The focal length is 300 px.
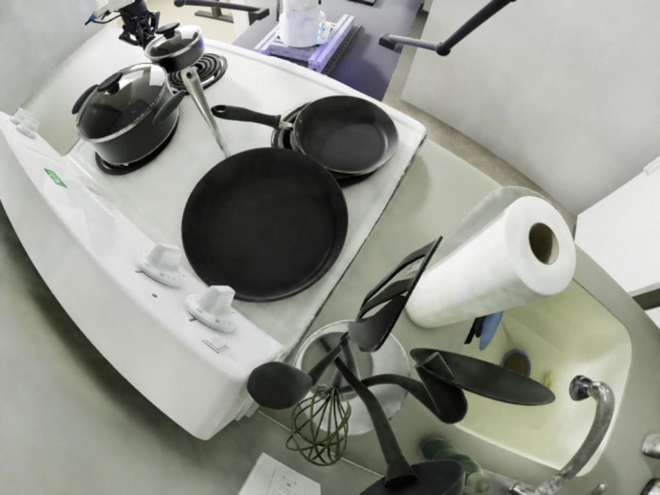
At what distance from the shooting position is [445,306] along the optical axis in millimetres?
350

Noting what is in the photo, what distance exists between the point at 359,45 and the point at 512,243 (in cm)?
107.8

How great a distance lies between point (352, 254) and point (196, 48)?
603 mm

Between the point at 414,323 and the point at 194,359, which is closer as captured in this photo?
the point at 194,359

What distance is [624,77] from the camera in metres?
0.78

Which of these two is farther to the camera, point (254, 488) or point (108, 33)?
point (108, 33)

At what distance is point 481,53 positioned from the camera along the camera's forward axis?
1.25 meters

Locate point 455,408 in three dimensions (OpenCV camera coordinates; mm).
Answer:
(99, 127, 199)

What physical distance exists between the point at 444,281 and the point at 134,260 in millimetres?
341

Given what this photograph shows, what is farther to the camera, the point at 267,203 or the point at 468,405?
the point at 468,405

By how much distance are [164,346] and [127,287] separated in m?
0.06

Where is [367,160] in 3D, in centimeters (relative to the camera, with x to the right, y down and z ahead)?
(7.2, -16.8, 56.2)

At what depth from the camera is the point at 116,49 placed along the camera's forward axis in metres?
0.70

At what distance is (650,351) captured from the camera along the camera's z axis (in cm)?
46.9

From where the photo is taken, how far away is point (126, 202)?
51.6 cm

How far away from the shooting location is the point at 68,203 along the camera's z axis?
250 mm

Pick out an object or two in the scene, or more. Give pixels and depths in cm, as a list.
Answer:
- cookware [148, 87]: 45.9 cm
- stove knob [159, 263]: 25.1 cm
- black mixing spoon [273, 381]: 20.9 cm
- black cooking spoon [396, 477]: 17.3 cm
- black frying pan [281, 227]: 50.4 cm
- white paper towel roll [477, 267]: 26.2 cm

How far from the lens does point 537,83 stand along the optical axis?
117.8 centimetres
